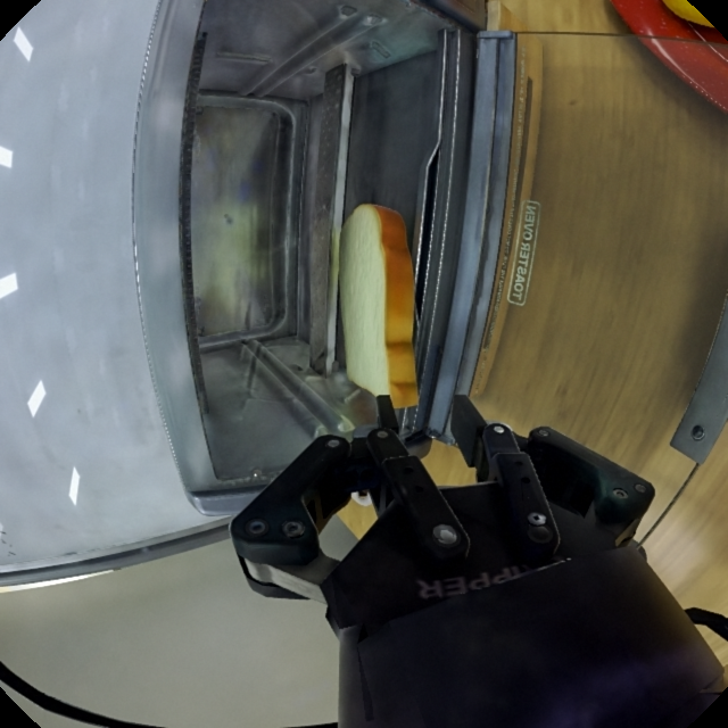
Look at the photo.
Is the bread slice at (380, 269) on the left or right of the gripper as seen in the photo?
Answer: left
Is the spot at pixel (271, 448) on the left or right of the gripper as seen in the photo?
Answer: left
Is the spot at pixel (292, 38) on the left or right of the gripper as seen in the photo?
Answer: left
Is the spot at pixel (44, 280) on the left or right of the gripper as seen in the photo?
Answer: left
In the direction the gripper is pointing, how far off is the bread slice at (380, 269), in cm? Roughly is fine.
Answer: 4 centimeters
